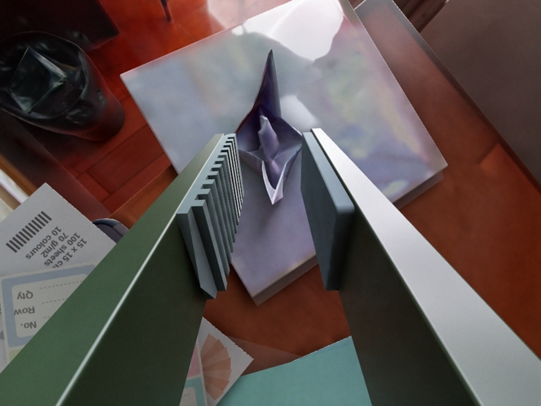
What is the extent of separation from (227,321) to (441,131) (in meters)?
0.203

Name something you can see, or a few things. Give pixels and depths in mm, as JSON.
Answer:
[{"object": "bin", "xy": [74, 91], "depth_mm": 727}, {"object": "white printed card", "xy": [39, 236], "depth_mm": 112}, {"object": "purple paper boat", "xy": [268, 135], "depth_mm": 111}]

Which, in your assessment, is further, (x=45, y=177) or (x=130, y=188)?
(x=130, y=188)

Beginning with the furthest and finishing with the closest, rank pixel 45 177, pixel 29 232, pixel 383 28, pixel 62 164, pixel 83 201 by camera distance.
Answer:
1. pixel 62 164
2. pixel 83 201
3. pixel 45 177
4. pixel 383 28
5. pixel 29 232

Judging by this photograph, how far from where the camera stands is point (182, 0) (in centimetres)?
88.0

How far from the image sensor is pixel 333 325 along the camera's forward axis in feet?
0.476

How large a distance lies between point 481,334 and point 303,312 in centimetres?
13.9

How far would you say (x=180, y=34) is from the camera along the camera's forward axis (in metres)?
0.873

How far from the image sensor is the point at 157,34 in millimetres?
860

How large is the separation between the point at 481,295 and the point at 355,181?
200 millimetres

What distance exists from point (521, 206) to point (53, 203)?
0.316m

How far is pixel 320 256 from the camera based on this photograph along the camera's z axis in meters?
0.051

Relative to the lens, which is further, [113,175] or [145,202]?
[113,175]

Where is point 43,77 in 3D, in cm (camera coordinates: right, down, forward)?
(-68.9, -37.9, 65.6)

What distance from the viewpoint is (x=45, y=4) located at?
0.635 metres

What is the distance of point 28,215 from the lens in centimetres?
11.2

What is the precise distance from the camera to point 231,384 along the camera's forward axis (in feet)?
0.405

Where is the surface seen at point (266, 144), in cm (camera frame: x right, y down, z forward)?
(-0.2, -3.0, 11.2)
